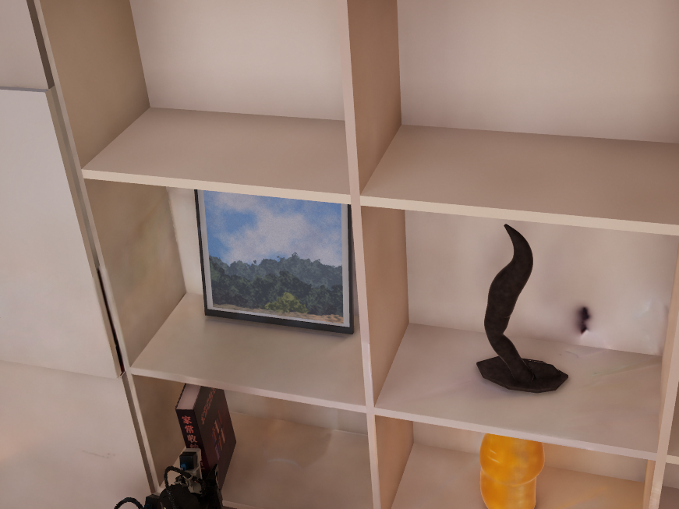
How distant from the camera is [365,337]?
1.694 meters

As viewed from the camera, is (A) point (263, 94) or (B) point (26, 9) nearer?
(B) point (26, 9)

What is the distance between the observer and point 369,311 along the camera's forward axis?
1674 mm

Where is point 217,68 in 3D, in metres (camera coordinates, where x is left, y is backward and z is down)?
(0.231, -1.802, -0.352)

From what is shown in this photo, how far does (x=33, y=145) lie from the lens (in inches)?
64.85

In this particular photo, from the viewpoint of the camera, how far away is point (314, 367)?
74.43 inches

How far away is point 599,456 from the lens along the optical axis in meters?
2.031

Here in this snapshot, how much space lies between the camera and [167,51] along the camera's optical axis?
5.953 feet

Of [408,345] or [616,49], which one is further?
[408,345]

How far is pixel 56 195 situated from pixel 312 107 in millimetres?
494

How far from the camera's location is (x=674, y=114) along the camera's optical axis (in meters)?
1.584

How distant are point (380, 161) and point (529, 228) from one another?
1.126ft

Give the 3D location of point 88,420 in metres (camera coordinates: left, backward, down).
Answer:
(0.540, -2.037, 0.357)

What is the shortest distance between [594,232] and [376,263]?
0.412 metres

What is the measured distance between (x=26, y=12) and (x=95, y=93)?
0.220 metres

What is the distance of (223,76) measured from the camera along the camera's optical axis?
1807 millimetres

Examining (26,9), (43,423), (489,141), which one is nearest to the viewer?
(26,9)
